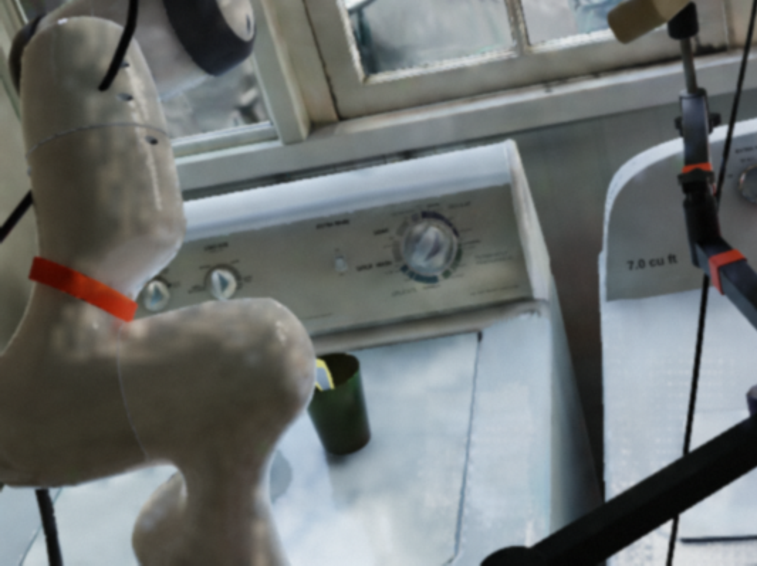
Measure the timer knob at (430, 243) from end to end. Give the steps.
Real span: about 6.5 cm
Endpoints: (410, 265), (445, 229)
Span in the image = sqrt((445 - 410)^2 + (265 - 229)^2) = 50 px
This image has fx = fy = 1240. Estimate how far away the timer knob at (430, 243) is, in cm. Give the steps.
Depth = focal length * real span / span in the image = 1240 * 6.5 / 50 = 161.2 cm
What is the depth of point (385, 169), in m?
1.656
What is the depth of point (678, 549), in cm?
116.9
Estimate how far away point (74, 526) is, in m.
1.422
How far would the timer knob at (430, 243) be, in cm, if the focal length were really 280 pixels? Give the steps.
Depth = focal length * real span / span in the image = 280 * 6.5 / 50 = 36.4 cm
